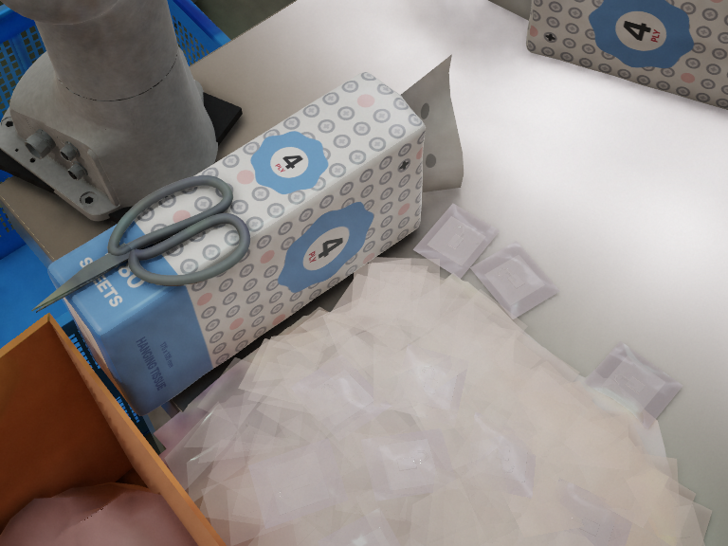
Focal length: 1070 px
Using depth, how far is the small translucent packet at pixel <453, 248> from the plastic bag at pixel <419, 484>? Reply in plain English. I get 26.0 centimetres.
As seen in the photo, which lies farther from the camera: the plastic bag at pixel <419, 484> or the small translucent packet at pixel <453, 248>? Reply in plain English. It would be the small translucent packet.
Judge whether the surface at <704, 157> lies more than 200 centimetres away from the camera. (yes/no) no
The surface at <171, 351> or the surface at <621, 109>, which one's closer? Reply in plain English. The nearer one is the surface at <171, 351>.
